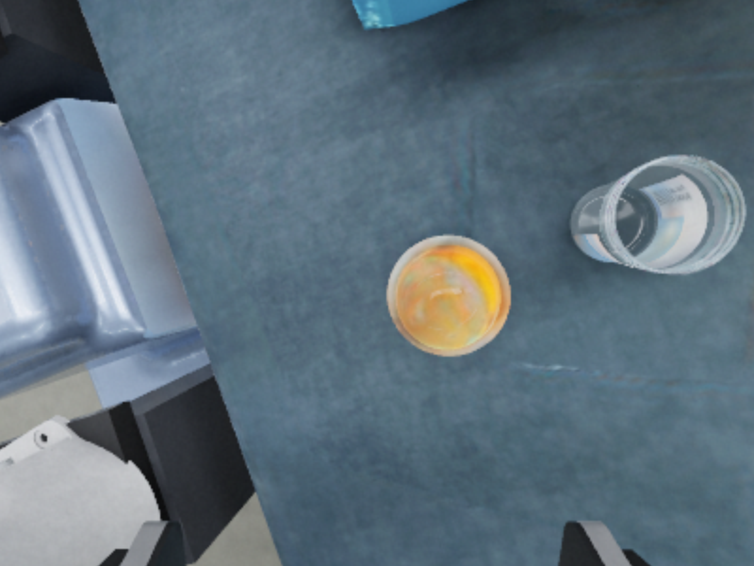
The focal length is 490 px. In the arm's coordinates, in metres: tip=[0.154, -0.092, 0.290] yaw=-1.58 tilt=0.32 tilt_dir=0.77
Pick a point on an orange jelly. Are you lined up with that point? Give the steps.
Orange jelly: pixel (438, 287)
Spot straight below the gripper: (434, 343)
Error right in the image ≈ 0.003 m
Error up in the image ≈ 0.039 m
Image right, in the arm's axes = (cos(yaw), sin(yaw)) = (cos(-1.58), sin(-1.58)) = (-0.009, -1.000)
Image up, in the arm's axes = (-sin(yaw), cos(yaw)) = (1.000, -0.009)
Move = error right * image right + error up * image up = 0.003 * (-0.009, -1.000) + 0.039 * (1.000, -0.009) = (0.039, -0.003) m
New position = tip + move = (0.154, -0.092) + (0.039, -0.003) = (0.193, -0.095) m
Distance to move = sqrt(0.039^2 + (-0.003)^2) = 0.039 m
Lined up (within 0.02 m)? 0.039 >= 0.02, so no
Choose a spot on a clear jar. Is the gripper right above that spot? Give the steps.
Clear jar: pixel (700, 208)
Spot straight below the gripper: (434, 343)
Error right in the image ≈ 0.141 m
Error up in the image ≈ 0.085 m
Image right, in the arm's axes = (cos(yaw), sin(yaw)) = (cos(-1.58), sin(-1.58)) = (-0.009, -1.000)
Image up, in the arm's axes = (-sin(yaw), cos(yaw)) = (1.000, -0.009)
Move = error right * image right + error up * image up = 0.141 * (-0.009, -1.000) + 0.085 * (1.000, -0.009) = (0.084, -0.142) m
New position = tip + move = (0.154, -0.092) + (0.084, -0.142) = (0.238, -0.234) m
Distance to move = sqrt(0.084^2 + (-0.142)^2) = 0.165 m
Lined up (within 0.02 m)? 0.165 >= 0.02, so no
